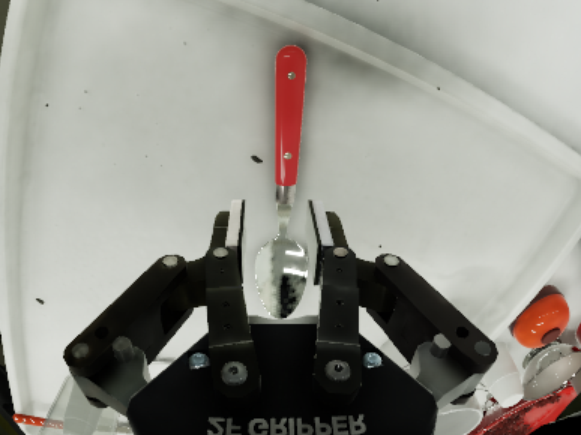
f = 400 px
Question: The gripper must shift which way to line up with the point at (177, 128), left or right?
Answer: Easy: left.

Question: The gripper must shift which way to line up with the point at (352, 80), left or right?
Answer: Easy: right.

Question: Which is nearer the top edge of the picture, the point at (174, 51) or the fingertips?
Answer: The point at (174, 51) is closer to the top edge than the fingertips.

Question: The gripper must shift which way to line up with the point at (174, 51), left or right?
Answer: Easy: left.

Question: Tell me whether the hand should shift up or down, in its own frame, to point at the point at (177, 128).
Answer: Move up.

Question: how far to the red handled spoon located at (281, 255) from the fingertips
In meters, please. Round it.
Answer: 0.10 meters away.

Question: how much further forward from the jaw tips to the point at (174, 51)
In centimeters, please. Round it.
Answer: Estimated 7 centimeters.

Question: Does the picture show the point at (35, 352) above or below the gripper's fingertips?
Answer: In the picture, the point at (35, 352) is below the gripper's fingertips.

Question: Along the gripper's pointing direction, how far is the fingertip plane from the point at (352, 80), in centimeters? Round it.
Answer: 7 centimeters or so.

